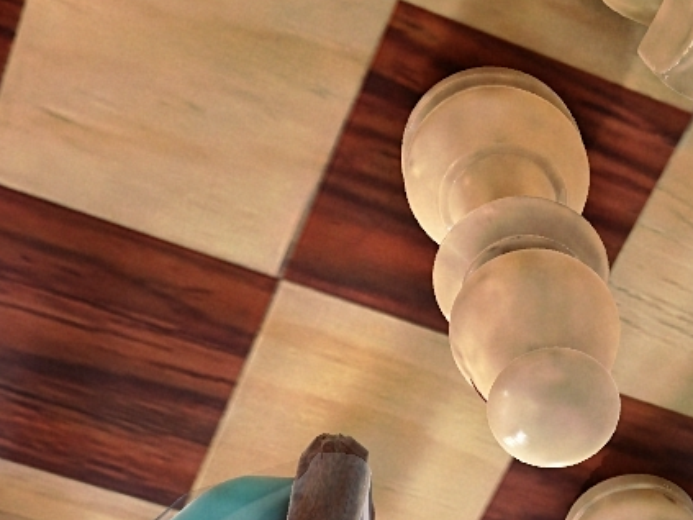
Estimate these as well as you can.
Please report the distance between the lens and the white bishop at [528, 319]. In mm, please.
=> The white bishop at [528, 319] sits about 82 millimetres away.
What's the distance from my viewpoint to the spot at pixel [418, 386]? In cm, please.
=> It's 13.0 centimetres away.
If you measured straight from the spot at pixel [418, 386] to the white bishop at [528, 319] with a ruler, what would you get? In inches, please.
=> approx 1.9 inches
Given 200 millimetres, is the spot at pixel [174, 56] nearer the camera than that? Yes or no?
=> yes
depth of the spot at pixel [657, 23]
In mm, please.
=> It's 86 millimetres away.
